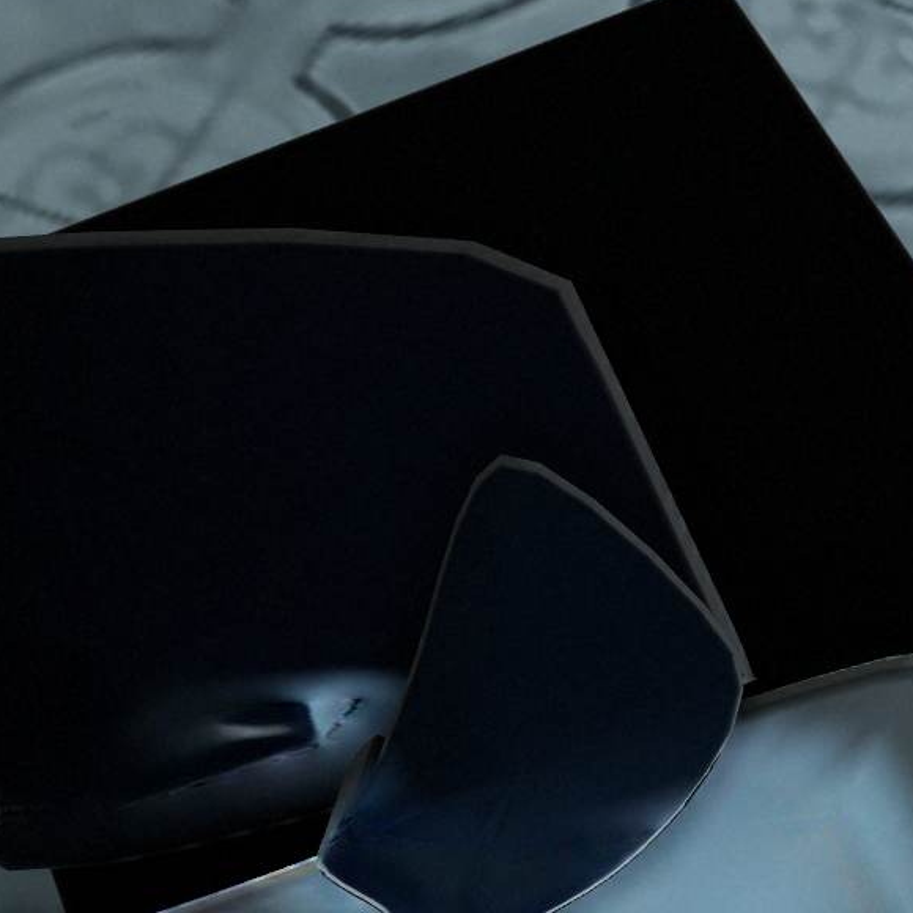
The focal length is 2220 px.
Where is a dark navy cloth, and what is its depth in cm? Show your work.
Location: (517, 682)
Endpoints: (412, 667), (697, 790)
Apparent size = sqrt((697 - 412)^2 + (790 - 667)^2) = 310 px
Physical size: about 7.7 cm
Distance from the camera = focal length * physical size / apparent size = 2220 * 7.7 / 310 = 55.1 cm
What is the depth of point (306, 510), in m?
0.604
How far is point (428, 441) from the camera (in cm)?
62.4
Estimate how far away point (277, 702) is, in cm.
57.8
